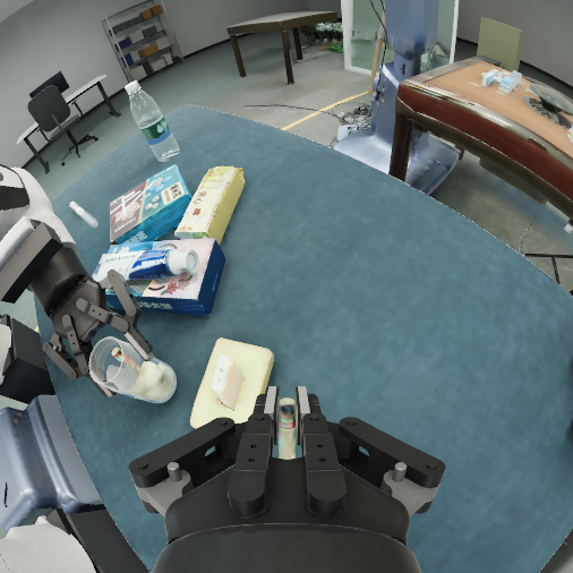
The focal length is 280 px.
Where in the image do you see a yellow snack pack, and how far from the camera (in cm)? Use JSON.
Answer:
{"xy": [204, 217], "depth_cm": 40.9}

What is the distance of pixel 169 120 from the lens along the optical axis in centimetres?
78.2

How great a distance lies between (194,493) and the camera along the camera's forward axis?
0.08 m

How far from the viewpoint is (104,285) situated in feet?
0.90

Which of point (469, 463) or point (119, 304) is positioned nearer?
point (469, 463)

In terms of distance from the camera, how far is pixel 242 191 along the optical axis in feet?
1.64

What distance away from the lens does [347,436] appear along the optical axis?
0.12 m

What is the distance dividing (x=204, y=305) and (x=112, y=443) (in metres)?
0.24

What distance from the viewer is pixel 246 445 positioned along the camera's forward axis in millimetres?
101

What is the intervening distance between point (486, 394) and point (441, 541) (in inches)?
7.30

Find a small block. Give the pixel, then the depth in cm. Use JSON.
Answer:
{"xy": [231, 382], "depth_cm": 27.3}

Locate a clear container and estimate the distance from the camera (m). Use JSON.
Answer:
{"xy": [125, 378], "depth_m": 0.239}

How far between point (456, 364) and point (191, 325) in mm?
352

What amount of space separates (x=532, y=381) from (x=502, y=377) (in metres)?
0.05

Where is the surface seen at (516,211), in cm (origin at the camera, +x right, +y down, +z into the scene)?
(140.5, -46.2, 127.0)

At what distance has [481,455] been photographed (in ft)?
0.75

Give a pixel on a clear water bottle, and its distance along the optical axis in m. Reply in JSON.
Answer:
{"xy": [157, 127], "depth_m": 0.540}

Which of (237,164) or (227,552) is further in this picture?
(237,164)

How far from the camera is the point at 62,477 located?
1.028 ft

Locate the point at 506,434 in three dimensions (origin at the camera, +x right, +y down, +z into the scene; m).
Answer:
(0.265, 0.177, 0.232)
